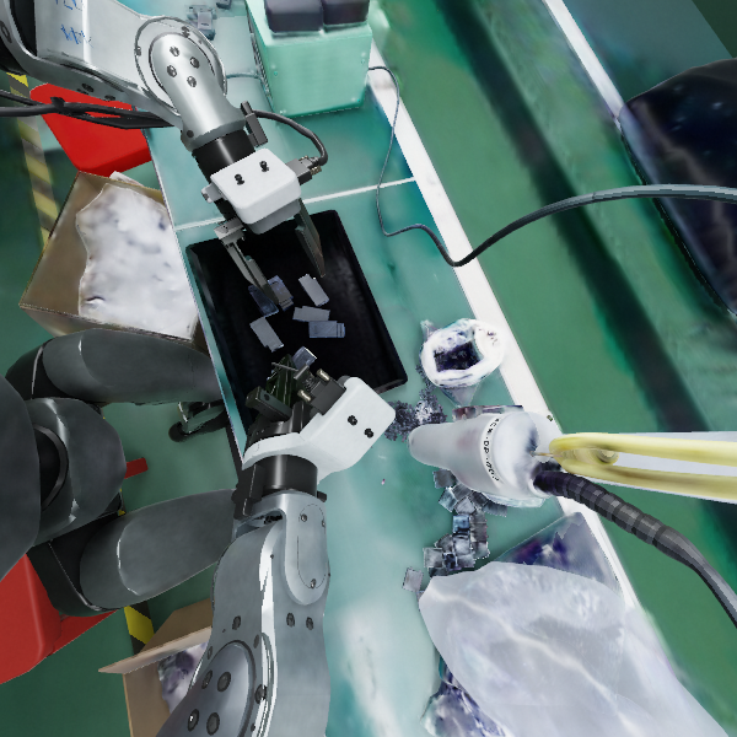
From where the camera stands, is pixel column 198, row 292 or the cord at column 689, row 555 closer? Pretty sure it's the cord at column 689, row 555.
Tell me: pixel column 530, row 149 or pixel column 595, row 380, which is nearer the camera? That's pixel column 595, row 380.
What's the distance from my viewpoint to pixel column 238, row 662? It's about 14.6 cm away.
